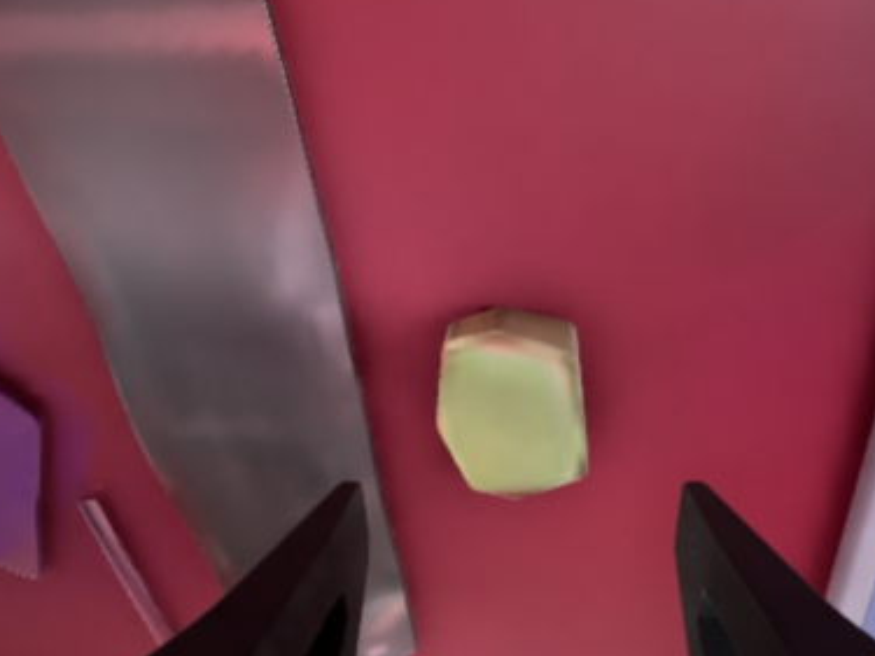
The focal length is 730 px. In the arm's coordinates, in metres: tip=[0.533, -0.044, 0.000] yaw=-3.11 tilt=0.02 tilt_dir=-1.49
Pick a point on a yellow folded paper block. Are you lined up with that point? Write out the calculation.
Yellow folded paper block: pixel (507, 421)
Spot straight below the gripper: (522, 416)
Error right in the image ≈ -0.002 m
Error up in the image ≈ -0.002 m
Image right, in the arm's axes = (cos(yaw), sin(yaw)) = (cos(-3.11), sin(-3.11)) = (-1.000, -0.032)
Image up, in the arm's axes = (-sin(yaw), cos(yaw)) = (0.032, -1.000)
Move = error right × image right + error up × image up = -0.002 × (-1.000, -0.032) + (-0.002) × (0.032, -1.000) = (0.002, 0.002) m
Target = tip + move = (0.533, -0.044) + (0.002, 0.002) = (0.535, -0.042) m
Length of the move = √(0.002² + 0.002²) = 0.003 m
Lined up (within 0.02 m)? 0.003 < 0.02, so yes
